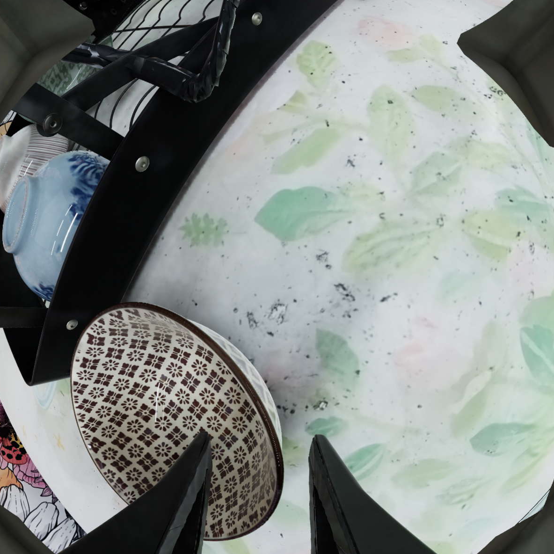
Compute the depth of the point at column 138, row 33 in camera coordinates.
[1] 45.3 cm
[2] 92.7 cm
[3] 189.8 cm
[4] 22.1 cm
[4]
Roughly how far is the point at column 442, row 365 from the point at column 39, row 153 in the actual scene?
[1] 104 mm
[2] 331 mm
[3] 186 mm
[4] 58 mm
[2]
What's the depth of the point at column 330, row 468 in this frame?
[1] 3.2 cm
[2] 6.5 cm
[2]
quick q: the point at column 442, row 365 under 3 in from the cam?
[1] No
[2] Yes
[1]
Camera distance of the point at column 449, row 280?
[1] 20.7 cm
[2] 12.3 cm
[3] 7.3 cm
[2]
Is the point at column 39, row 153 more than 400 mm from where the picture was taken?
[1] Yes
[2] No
[2]
